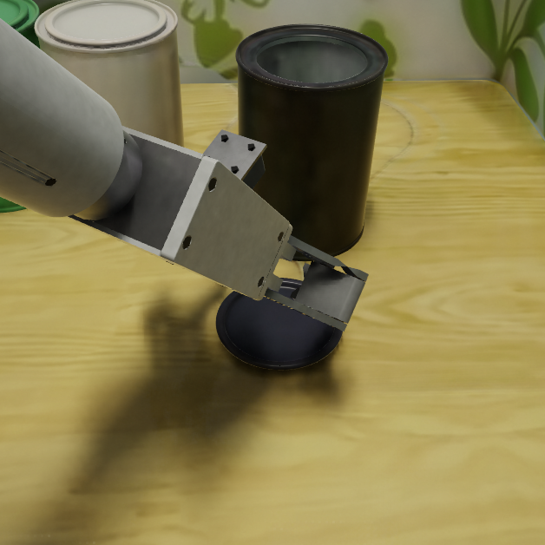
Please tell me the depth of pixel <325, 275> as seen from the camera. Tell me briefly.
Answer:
Maybe 37.0 centimetres.
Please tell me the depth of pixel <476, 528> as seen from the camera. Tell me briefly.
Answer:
Maybe 36.4 centimetres.
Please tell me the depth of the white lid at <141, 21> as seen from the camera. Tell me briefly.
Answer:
Maybe 51.3 centimetres.
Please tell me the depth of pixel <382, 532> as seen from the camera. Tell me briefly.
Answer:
Maybe 36.0 centimetres.
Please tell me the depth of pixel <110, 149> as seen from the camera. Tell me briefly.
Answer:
Maybe 23.0 centimetres.
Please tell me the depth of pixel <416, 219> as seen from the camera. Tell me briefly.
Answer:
Maybe 57.0 centimetres.
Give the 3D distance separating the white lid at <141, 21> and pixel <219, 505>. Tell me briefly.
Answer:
~34.8 centimetres
